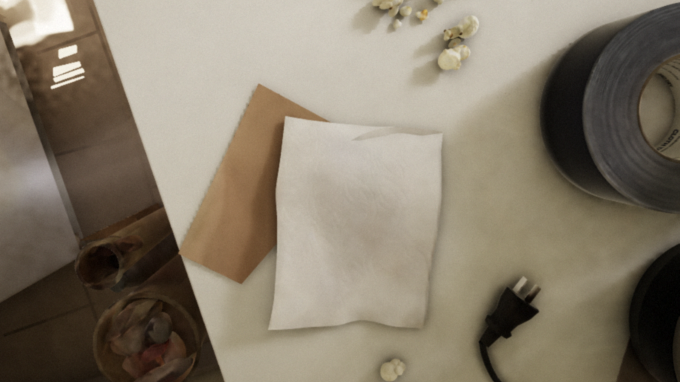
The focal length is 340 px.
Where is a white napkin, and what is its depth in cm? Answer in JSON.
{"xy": [352, 262], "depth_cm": 29.7}
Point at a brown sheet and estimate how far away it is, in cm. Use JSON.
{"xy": [249, 179], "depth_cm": 29.8}
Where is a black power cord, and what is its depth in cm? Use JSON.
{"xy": [515, 308], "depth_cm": 28.3}
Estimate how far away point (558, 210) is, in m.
0.298
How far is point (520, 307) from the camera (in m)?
0.282
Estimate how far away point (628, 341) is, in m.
0.302
